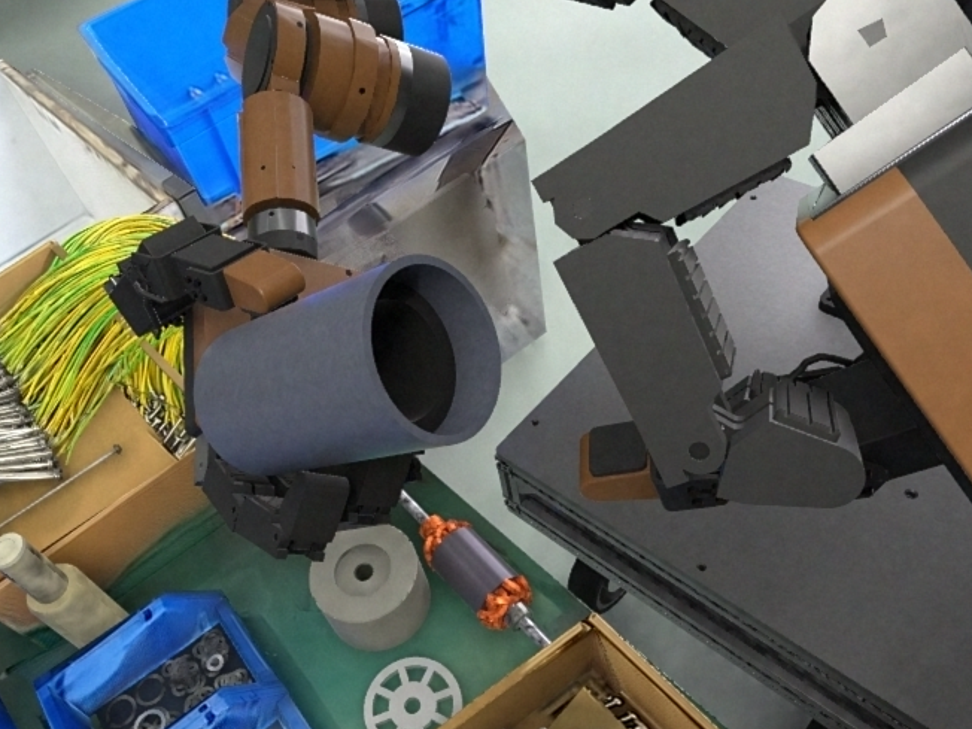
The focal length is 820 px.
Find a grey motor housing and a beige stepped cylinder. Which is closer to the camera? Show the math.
Grey motor housing: pixel (324, 401), depth ≈ 30.5 cm
Beige stepped cylinder: pixel (57, 594), depth ≈ 62.2 cm
Depths: 30.5 < 62.2
Closer: grey motor housing
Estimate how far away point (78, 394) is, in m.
0.773
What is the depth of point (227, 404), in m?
0.349
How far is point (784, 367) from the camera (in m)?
0.957
